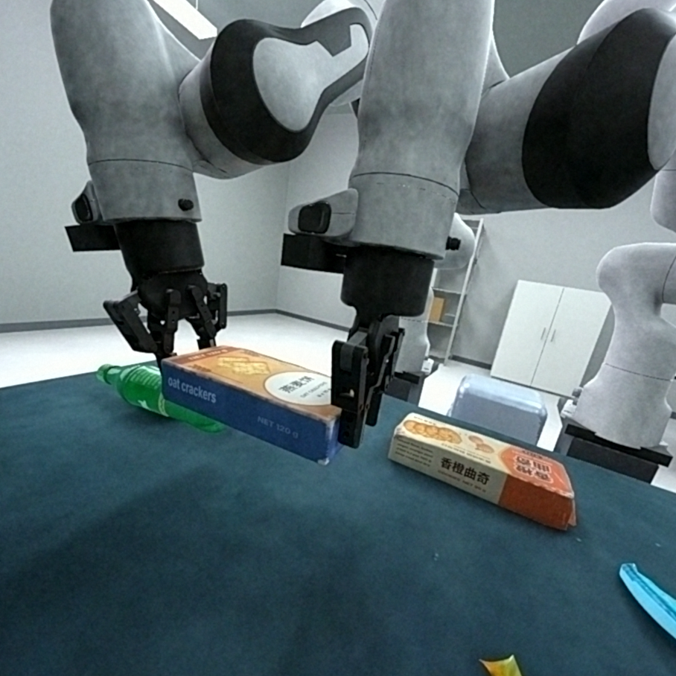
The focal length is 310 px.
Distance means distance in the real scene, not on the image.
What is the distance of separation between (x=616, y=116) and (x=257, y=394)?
309 mm

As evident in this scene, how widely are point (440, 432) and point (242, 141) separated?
1.395 ft

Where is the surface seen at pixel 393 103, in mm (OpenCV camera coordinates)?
(37, -150, 207)

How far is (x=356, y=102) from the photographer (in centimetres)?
59.8

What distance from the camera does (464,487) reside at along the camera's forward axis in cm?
38.4

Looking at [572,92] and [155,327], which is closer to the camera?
[572,92]

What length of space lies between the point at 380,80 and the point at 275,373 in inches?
10.39

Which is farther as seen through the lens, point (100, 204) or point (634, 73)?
point (100, 204)

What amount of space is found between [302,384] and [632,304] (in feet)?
2.177

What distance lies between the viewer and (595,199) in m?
0.197

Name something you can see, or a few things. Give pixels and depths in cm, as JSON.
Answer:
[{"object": "orange biscuit box", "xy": [543, 496], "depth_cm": 33.9}]

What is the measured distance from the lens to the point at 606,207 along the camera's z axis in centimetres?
20.7

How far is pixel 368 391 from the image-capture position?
0.253 meters

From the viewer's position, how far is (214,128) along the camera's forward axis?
0.297 metres

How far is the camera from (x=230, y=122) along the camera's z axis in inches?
10.94

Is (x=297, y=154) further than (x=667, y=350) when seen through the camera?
No

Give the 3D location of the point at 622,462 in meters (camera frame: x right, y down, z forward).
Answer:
(0.563, 0.251, 0.558)

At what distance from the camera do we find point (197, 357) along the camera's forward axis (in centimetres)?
35.1
